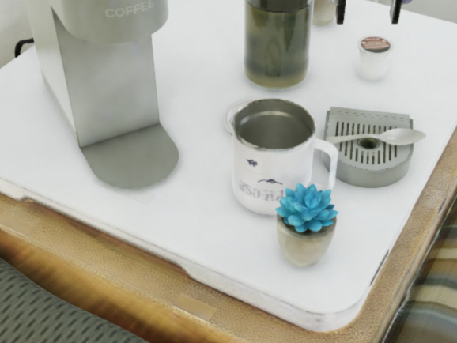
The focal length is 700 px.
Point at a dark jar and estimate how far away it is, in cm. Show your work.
Pixel: (266, 27)
Endpoints: (243, 24), (311, 26)
Apparent size = √((311 - 243)² + (26 - 24)²) = 68 px
Real size ≈ 8.8 cm
Depth = focal length · real size / apparent size = 700 · 8.8 / 68 = 90.6 cm
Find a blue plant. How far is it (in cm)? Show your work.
Pixel: (306, 247)
Endpoints: (306, 188), (306, 266)
Apparent size = 266 - 188 = 78 px
Real size ≈ 8.1 cm
Depth = focal length · real size / apparent size = 700 · 8.1 / 78 = 72.7 cm
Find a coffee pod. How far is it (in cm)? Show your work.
Pixel: (374, 70)
Endpoints: (375, 35), (375, 80)
Apparent size = 80 - 35 = 45 px
Real size ≈ 6.1 cm
Depth = focal length · real size / apparent size = 700 · 6.1 / 45 = 94.9 cm
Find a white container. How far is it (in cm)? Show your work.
Pixel: (273, 146)
Endpoints: (232, 156), (337, 156)
Apparent size = 337 - 232 = 105 px
Real size ≈ 11.3 cm
Depth = focal length · real size / apparent size = 700 · 11.3 / 105 = 75.3 cm
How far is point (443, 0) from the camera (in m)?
1.483
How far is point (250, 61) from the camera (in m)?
0.937
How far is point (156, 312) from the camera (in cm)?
76.1
